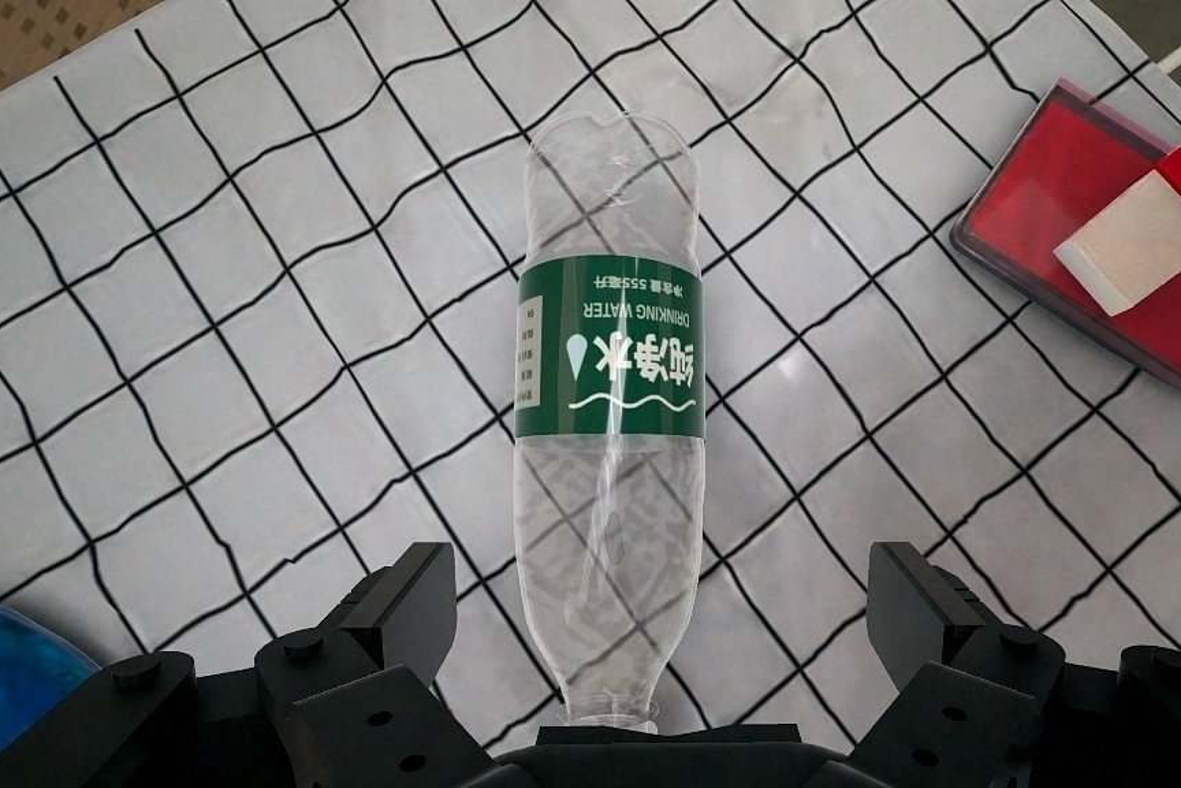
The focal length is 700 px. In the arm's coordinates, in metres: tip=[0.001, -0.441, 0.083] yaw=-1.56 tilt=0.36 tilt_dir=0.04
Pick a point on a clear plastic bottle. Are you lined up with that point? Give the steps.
Clear plastic bottle: at (623, 323)
Going straight down, the gripper lands at: (664, 560)
Error right in the image ≈ -0.012 m
Error up in the image ≈ 0.069 m
Image right, in the arm's axes = (cos(yaw), sin(yaw)) = (cos(-1.56), sin(-1.56)) = (0.011, -1.000)
Image up, in the arm's axes = (-sin(yaw), cos(yaw)) = (1.000, 0.011)
Move = error right × image right + error up × image up = -0.012 × (0.011, -1.000) + 0.069 × (1.000, 0.011) = (0.069, 0.013) m
Target = tip + move = (0.001, -0.441) + (0.069, 0.013) = (0.070, -0.428) m
Distance to move = √(0.069² + 0.013²) = 0.070 m
Lined up (within 0.02 m)? 0.070 ≥ 0.02, so no
